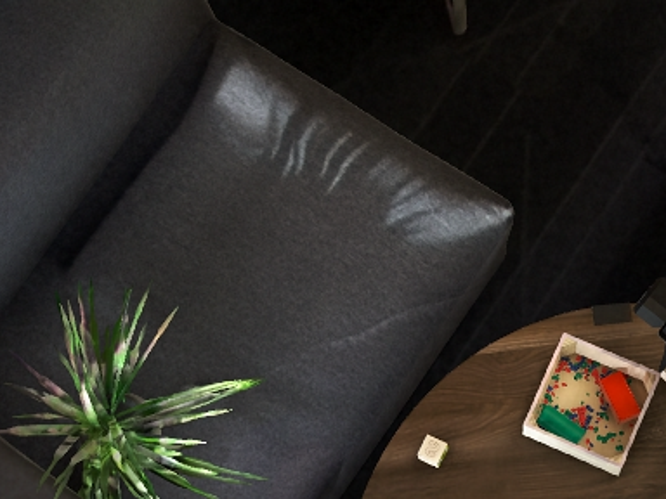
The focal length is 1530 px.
<question>Which is farther out, the wooden cube located at <430, 453> or the potted plant located at <115, 434>?</question>
<answer>The potted plant is more distant.</answer>
<question>Please tell me the depth of the red block located at <630, 411> as seen from the camera.</question>
<answer>I'd estimate 1.9 m.</answer>
<question>What's the straight distance from the wooden cube located at <430, 453> over to the potted plant located at <115, 434>?</question>
<answer>Straight line: 0.7 m.</answer>
